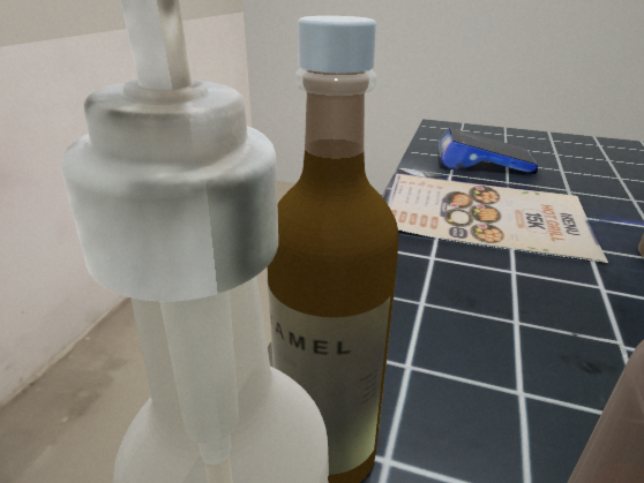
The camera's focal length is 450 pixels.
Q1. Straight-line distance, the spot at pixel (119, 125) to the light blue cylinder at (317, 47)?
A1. 12.1 cm

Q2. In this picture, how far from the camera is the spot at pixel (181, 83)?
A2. 9.0 cm

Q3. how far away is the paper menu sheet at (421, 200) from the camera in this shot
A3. 71.7 cm

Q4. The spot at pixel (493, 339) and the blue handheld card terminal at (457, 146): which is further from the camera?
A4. the blue handheld card terminal at (457, 146)

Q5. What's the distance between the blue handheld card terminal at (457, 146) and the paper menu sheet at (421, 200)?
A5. 16.7 cm

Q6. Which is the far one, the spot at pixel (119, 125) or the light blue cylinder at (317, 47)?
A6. the light blue cylinder at (317, 47)

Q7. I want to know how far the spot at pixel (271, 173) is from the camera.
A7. 9.8 cm

